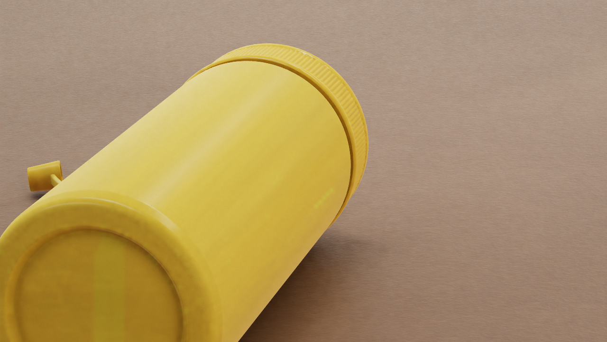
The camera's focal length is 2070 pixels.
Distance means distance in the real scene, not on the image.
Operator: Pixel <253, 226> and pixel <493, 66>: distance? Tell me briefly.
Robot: About 36.1 centimetres.
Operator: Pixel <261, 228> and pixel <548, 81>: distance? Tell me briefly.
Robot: About 33.2 centimetres.
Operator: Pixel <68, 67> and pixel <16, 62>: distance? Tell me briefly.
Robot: About 2.9 centimetres.
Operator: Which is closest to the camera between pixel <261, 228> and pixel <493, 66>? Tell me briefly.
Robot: Should be pixel <261, 228>.
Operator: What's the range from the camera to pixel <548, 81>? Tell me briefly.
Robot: Depth: 84.1 centimetres.
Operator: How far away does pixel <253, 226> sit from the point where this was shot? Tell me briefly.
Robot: Roughly 52.7 centimetres from the viewpoint.
